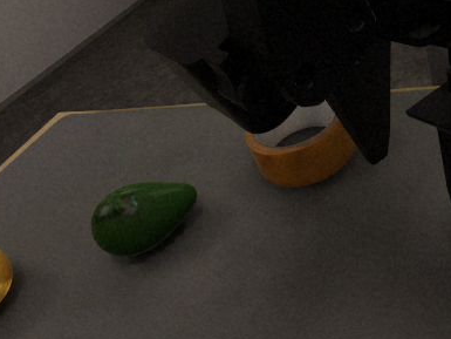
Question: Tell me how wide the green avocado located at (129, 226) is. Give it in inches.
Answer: 2.2

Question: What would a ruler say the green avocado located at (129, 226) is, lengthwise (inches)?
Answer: 3.5

